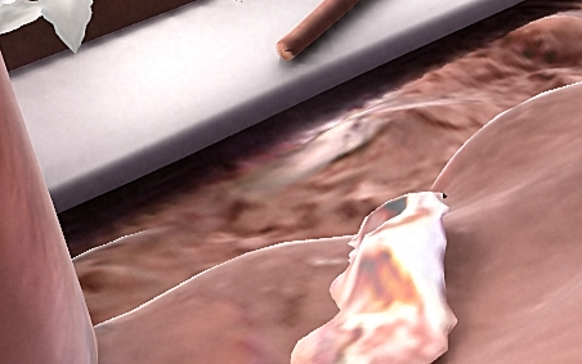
* **Distance (point (421, 266), the irregular pale fragment near (379, 301)):** 0.9 cm
* **point (421, 266) distance from lens:** 15.5 cm
* **point (34, 256) observed depth:** 11.1 cm
* **estimated 3D distance, point (267, 28) to point (356, 310):** 24.6 cm
* **depth of the irregular pale fragment near (379, 301):** 15.8 cm
